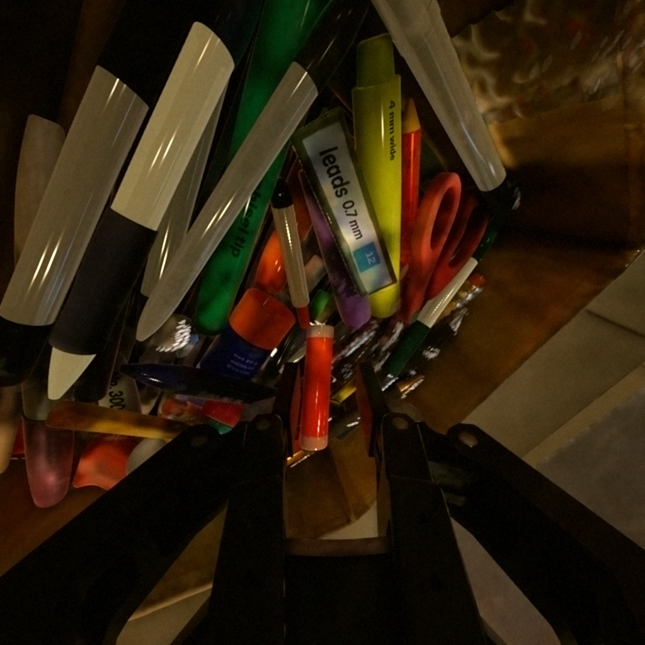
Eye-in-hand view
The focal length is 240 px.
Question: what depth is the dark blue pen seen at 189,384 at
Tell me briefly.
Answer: Depth: 8.5cm.

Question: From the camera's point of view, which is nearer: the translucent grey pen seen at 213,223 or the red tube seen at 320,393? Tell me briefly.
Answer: I'd say the translucent grey pen.

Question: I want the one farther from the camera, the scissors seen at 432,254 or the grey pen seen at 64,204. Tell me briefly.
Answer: The scissors is the farther one.

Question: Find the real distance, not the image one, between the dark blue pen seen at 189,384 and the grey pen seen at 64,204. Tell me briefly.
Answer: 5.9cm or so.

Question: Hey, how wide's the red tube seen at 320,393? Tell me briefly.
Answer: I'd estimate 1.5cm.

